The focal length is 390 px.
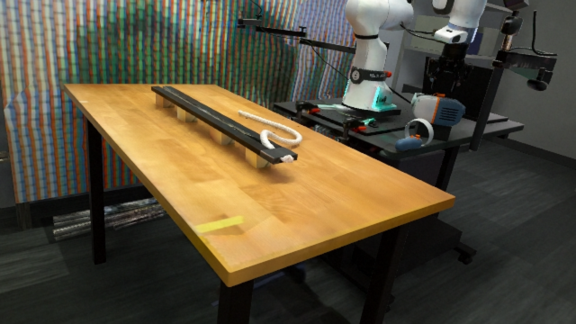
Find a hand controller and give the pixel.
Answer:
[418, 143]

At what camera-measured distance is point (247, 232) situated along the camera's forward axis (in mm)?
639

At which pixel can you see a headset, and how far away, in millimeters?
(427, 106), 1331 millimeters

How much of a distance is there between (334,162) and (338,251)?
795 millimetres

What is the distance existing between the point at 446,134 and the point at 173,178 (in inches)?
38.51

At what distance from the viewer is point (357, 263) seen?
1720 millimetres

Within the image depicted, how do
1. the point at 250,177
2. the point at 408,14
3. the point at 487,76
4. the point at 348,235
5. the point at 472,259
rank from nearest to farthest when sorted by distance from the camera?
the point at 348,235, the point at 250,177, the point at 408,14, the point at 487,76, the point at 472,259

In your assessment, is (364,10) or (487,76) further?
(487,76)

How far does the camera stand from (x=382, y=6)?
1306 mm

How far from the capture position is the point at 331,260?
1739mm

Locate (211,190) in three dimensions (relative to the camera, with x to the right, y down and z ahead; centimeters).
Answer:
(-15.1, 5.6, 76.5)

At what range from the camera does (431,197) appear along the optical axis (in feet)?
2.89

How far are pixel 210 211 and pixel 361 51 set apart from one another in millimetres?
933

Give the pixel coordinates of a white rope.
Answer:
[268,133]

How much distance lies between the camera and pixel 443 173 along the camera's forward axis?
2.02 metres

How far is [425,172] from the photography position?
1314 mm

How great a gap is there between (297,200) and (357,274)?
1.03 metres

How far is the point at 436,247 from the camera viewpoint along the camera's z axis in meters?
1.84

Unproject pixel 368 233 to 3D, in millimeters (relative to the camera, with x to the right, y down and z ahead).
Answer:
(150, 133, 724)

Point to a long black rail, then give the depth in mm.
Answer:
(217, 123), 995 mm

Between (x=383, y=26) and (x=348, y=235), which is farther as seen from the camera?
(x=383, y=26)
